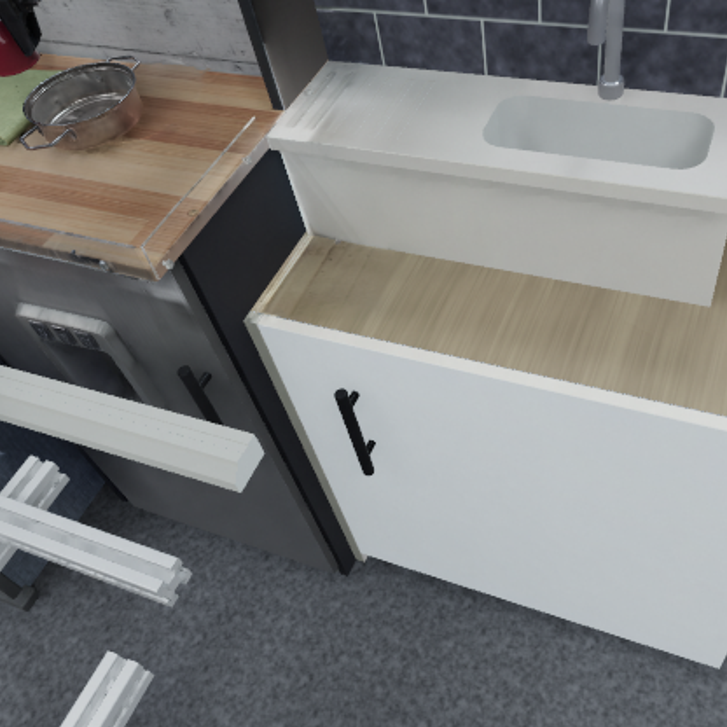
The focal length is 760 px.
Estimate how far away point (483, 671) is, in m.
0.93
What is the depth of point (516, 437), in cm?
64.4
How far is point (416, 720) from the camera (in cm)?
89.9
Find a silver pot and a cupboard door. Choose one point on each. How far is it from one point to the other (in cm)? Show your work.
Silver pot: pixel (63, 119), depth ≈ 68.1 cm
Cupboard door: pixel (533, 528), depth ≈ 76.5 cm
Gap in the image plane ≈ 57.8 cm
Depth gap = 76.5 − 68.1 = 8.4 cm
Straight-line distance = √(gap in the image plane² + depth gap²) = √(57.8² + 8.4²) = 58.4 cm
